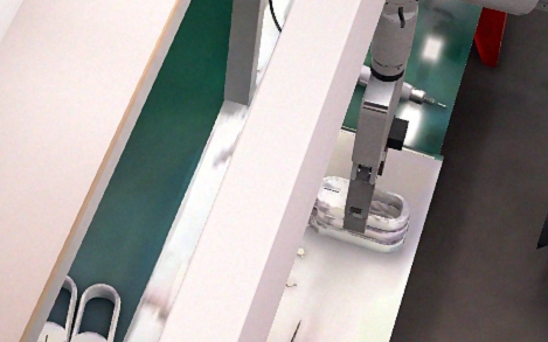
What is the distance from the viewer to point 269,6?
291.7 centimetres

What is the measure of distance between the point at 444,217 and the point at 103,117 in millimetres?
1614

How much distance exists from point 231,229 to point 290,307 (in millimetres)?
1364

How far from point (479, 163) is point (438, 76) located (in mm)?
889

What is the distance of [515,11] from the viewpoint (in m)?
2.32

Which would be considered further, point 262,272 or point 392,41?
point 392,41

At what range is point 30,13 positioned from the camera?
2.21 metres

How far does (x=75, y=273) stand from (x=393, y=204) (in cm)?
49.6

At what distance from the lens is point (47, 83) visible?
2143mm

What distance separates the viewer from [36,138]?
82.17 inches

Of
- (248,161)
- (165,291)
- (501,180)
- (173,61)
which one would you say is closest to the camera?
(248,161)

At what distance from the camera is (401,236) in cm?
258.5

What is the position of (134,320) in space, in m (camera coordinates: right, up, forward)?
(-0.206, -0.221, 2.502)

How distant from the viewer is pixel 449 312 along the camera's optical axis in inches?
136.51

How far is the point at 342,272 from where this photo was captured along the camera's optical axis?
257.8 cm

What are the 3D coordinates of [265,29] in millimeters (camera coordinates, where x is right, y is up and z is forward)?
(-14, 241, 2883)

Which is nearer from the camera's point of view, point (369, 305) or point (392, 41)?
point (392, 41)
